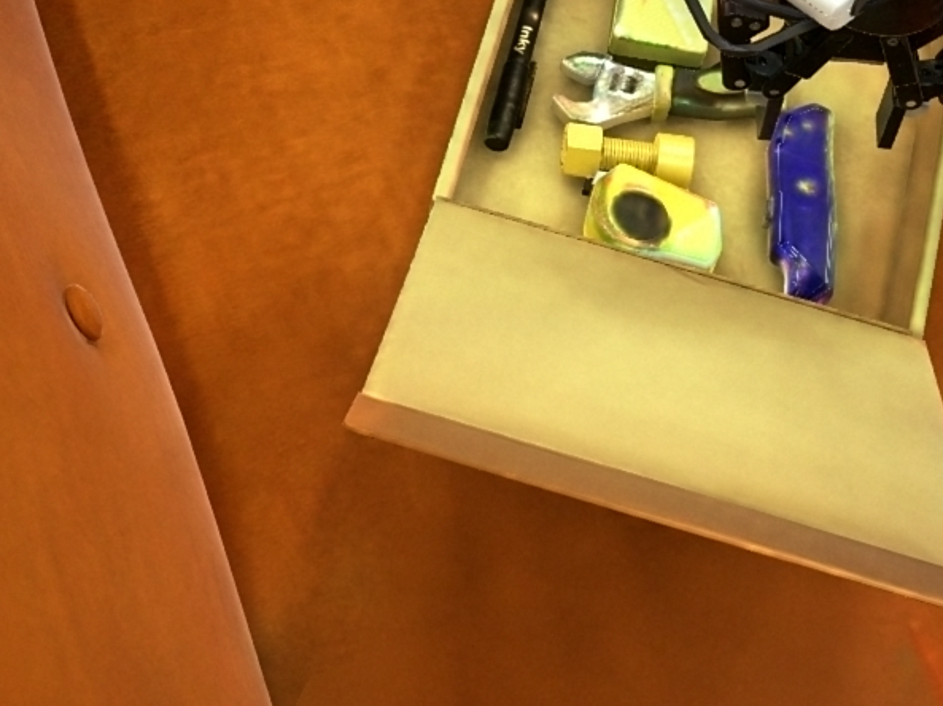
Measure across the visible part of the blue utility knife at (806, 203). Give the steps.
Actual size ≈ 3.6 cm
Edges: (766, 201), (836, 205)
Apparent size = √((836 − 766)² + (205 − 201)²) = 70 px
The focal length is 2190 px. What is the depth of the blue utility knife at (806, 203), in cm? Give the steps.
Depth = focal length × actual size / apparent size = 2190 × 3.6 / 70 = 112.6 cm
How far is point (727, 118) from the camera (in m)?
1.157
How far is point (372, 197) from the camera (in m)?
1.105
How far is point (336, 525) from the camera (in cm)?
101.7
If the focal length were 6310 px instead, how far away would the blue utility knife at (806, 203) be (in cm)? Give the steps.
Depth = focal length × actual size / apparent size = 6310 × 3.6 / 70 = 324.5 cm
